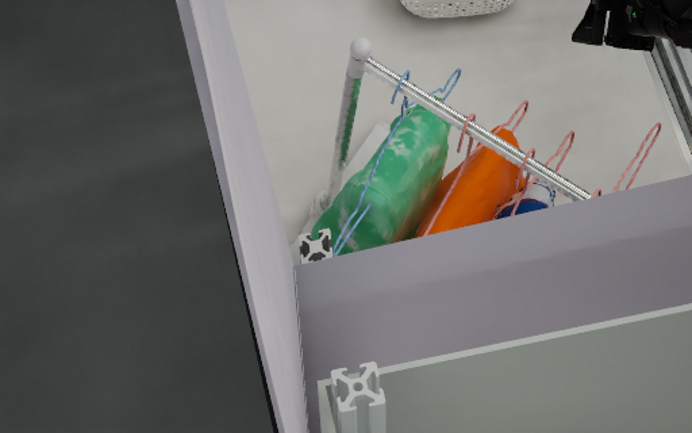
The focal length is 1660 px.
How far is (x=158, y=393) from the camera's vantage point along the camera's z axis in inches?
129.17

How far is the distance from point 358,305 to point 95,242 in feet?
6.30

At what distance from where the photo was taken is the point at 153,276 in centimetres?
341.2

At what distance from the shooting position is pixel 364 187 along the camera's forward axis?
228.8 cm

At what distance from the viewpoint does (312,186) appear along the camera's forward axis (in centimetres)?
262.5

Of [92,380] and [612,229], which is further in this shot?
[92,380]

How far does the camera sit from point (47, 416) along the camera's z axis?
10.697 feet

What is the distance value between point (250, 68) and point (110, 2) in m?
1.12

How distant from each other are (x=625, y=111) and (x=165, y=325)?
1.12m

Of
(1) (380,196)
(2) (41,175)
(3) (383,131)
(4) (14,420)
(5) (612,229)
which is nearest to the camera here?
(5) (612,229)

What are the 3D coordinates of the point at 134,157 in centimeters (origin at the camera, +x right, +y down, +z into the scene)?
(-45.3, -12.6, 355.7)

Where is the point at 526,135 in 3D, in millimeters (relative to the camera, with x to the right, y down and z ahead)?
(289, -129, 2665)

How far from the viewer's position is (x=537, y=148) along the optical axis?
8.703 feet

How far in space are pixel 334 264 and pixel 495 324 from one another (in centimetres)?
26.5

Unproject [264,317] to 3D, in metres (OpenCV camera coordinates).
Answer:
(-0.111, 0.137, 2.260)

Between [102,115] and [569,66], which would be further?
[102,115]

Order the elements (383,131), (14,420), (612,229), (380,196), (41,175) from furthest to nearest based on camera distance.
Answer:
(41,175) → (14,420) → (383,131) → (380,196) → (612,229)

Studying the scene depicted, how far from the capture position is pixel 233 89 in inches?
72.17

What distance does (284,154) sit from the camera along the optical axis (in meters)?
2.65

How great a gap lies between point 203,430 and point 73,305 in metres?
0.39

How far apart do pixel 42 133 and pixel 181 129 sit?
0.988ft

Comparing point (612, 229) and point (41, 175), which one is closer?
point (612, 229)

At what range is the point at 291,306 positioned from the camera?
1.67 m
